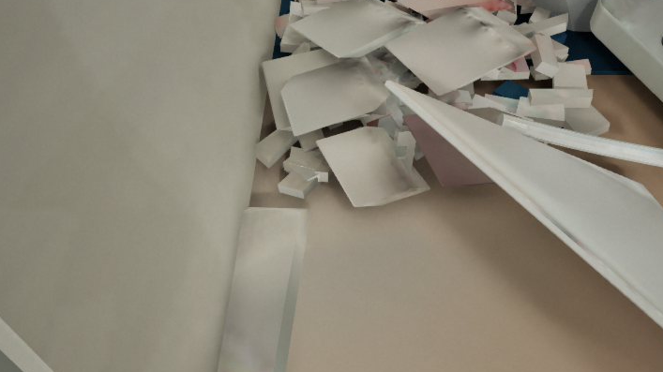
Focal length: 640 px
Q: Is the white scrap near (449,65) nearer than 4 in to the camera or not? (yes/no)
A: no
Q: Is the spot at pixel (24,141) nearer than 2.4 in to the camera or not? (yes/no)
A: no
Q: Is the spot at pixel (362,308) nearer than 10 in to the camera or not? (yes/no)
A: yes
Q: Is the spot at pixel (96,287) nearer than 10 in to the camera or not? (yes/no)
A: yes
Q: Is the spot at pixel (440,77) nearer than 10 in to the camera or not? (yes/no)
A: yes
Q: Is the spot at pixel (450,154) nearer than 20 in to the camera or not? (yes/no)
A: yes
